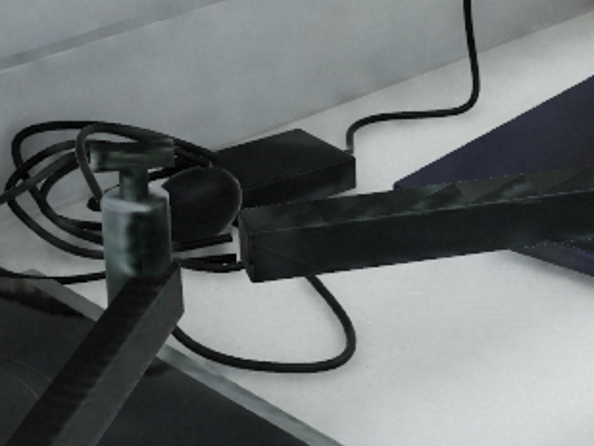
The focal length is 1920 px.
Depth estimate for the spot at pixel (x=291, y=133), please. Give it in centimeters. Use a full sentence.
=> The spot at pixel (x=291, y=133) sits 126.1 cm from the camera.
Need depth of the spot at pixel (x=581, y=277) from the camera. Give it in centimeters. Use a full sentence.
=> The camera is separated from the spot at pixel (x=581, y=277) by 111.3 cm.
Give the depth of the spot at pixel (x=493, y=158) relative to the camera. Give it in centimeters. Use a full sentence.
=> Along the camera's viewing axis, the spot at pixel (x=493, y=158) is 121.7 cm out.
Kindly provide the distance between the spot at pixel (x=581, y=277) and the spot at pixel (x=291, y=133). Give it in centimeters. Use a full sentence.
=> In the real scene, the spot at pixel (x=581, y=277) and the spot at pixel (x=291, y=133) are separated by 24.2 cm, point to point.
